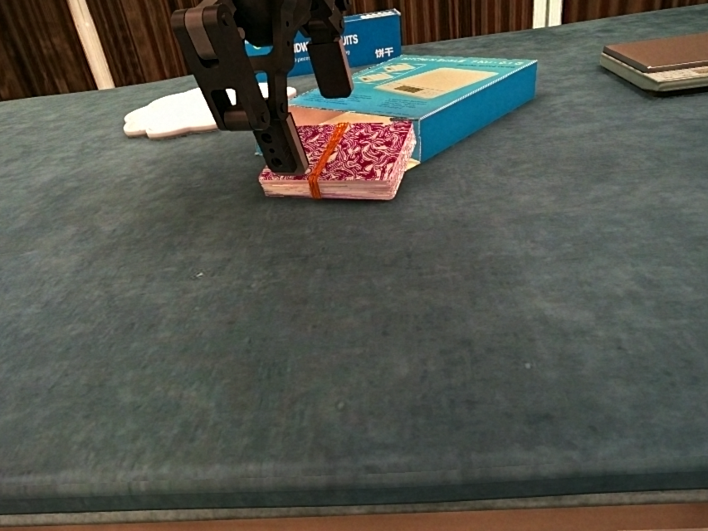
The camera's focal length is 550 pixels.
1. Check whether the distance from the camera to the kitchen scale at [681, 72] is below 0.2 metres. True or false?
false
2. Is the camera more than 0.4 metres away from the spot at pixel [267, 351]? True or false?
false
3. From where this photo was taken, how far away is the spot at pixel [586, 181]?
approx. 0.321 metres
